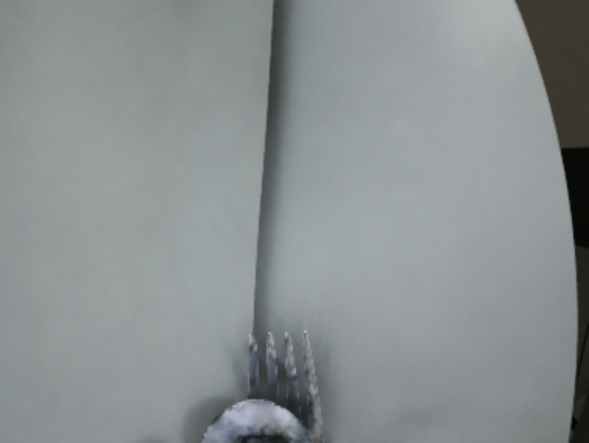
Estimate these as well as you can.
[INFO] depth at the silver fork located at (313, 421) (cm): 12
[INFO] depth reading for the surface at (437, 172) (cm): 12
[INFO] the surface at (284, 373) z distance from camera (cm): 12
